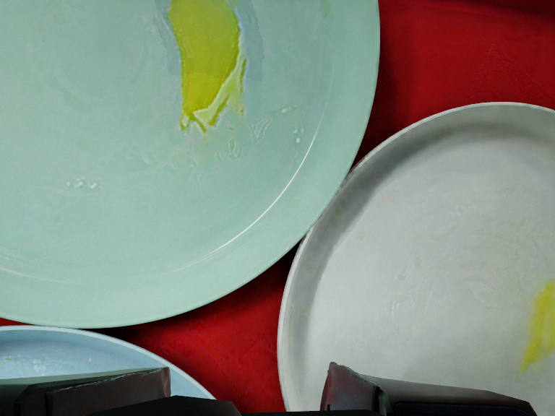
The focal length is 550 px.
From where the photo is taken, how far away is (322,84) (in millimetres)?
205

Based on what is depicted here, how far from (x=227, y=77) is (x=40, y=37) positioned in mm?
63

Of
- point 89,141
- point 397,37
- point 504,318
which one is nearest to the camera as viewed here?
point 89,141

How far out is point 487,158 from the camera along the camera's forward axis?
0.775ft

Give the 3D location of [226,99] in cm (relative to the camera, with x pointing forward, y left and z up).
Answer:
(19.8, 1.8, 3.9)

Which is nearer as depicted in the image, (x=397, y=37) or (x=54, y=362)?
(x=54, y=362)

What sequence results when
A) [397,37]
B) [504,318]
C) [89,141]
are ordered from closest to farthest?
1. [89,141]
2. [397,37]
3. [504,318]

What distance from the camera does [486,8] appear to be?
232 mm

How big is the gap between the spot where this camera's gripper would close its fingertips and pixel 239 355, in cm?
7.7

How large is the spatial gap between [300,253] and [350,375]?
99 mm

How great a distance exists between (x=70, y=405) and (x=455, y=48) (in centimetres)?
20.6

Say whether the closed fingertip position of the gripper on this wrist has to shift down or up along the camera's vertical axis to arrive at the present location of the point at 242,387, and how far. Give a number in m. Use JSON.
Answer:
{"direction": "down", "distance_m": 0.025}

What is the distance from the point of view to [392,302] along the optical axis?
0.233 metres

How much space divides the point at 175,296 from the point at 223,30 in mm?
96

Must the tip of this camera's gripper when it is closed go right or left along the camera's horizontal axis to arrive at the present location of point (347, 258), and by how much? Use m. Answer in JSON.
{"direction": "right", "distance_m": 0.037}

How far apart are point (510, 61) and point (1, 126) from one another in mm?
205

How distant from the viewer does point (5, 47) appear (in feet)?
0.581

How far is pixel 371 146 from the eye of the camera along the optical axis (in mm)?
226

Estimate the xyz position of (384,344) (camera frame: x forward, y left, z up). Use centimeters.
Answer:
(23.4, -4.5, -5.8)

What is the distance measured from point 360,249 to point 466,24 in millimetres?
105

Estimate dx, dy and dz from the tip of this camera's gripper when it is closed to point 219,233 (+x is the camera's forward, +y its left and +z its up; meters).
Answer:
(0.063, 0.014, 0.039)

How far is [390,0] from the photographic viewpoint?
0.221 m

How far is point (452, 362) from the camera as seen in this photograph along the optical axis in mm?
243

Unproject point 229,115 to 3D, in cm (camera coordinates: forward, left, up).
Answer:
(20.0, 1.8, 3.4)

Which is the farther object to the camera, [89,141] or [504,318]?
[504,318]

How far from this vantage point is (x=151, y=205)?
201 mm

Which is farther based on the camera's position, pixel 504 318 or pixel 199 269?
pixel 504 318
